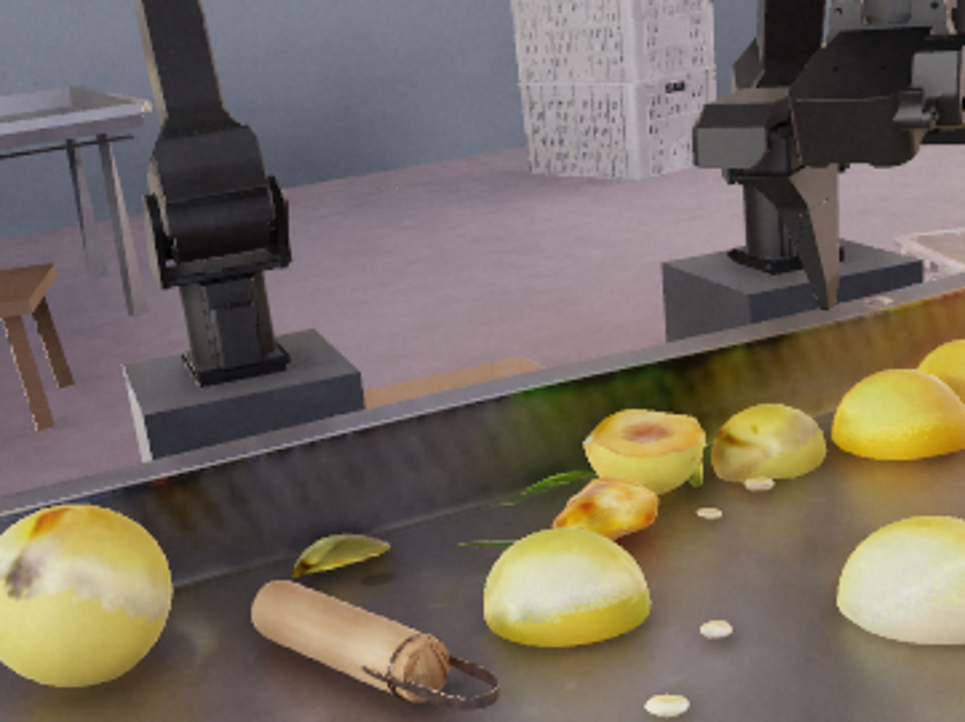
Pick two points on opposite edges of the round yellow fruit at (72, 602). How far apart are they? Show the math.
True size ≈ 6.6 cm
Opposite edges: (72, 506), (72, 687)
Size in the image = 687 − 506 = 181 px
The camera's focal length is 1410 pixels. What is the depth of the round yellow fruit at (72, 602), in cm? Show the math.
Depth = focal length × true size ÷ size in the image = 1410 × 6.6 ÷ 181 = 51.4 cm
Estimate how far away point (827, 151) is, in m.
0.566
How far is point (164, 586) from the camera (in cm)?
52.6
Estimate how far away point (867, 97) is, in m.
0.542
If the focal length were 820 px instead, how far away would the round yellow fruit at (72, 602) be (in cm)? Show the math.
Depth = focal length × true size ÷ size in the image = 820 × 6.6 ÷ 181 = 29.9 cm
